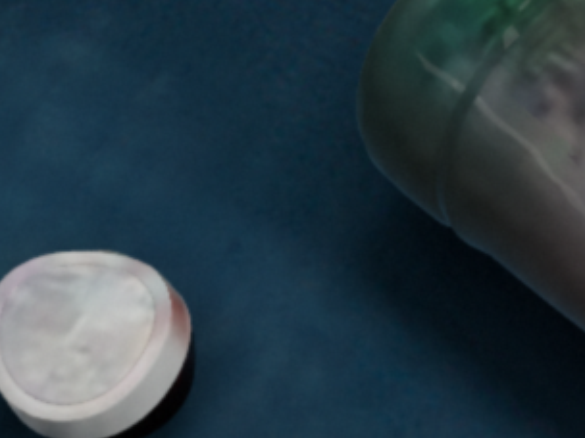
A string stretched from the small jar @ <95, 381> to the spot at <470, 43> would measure 0.094 m.
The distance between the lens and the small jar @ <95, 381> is 0.623 m.
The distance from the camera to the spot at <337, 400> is 0.644 m.
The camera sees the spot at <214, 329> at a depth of 0.659 m.
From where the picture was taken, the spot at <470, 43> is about 0.607 m away.
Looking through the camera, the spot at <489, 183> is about 0.606 m away.
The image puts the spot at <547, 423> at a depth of 0.631 m.
